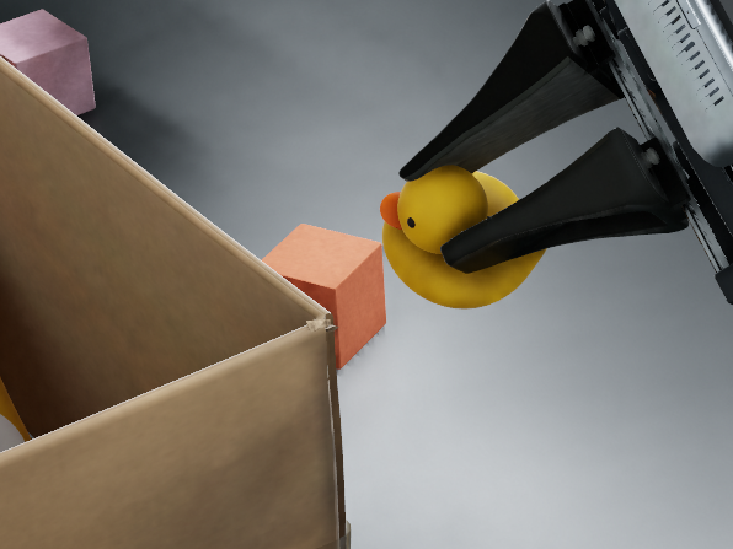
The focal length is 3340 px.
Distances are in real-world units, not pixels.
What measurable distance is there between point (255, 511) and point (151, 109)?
1.459ft

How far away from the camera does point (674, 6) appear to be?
3.082 feet

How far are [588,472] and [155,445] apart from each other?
0.828 ft

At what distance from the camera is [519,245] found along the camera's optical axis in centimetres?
104.2

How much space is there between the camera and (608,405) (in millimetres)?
1179

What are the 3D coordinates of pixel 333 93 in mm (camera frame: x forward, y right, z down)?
(1388, -14, -75)

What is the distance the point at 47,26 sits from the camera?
137.8 cm

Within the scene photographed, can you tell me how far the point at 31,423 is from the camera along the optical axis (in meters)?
1.169

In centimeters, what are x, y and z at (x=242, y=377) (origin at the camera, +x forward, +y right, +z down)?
(94.0, -3.5, 2.9)

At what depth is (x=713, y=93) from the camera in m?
0.935

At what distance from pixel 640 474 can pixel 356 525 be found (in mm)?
100

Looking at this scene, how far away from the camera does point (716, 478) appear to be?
113.7 cm

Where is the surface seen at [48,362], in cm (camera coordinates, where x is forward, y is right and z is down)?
(113.8, -10.8, 3.0)

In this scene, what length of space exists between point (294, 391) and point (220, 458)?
0.094ft

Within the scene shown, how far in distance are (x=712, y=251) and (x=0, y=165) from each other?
0.253 m

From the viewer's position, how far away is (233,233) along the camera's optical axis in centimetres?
129.4

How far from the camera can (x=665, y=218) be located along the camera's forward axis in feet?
3.352

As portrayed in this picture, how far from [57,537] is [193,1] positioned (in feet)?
1.885
